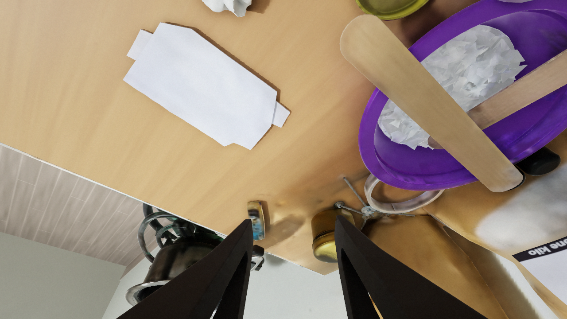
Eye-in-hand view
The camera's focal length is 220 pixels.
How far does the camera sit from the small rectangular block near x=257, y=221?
Around 12.8 inches.
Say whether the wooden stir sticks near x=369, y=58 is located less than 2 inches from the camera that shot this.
nope
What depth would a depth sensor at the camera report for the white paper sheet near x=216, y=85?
Depth: 7.8 inches.
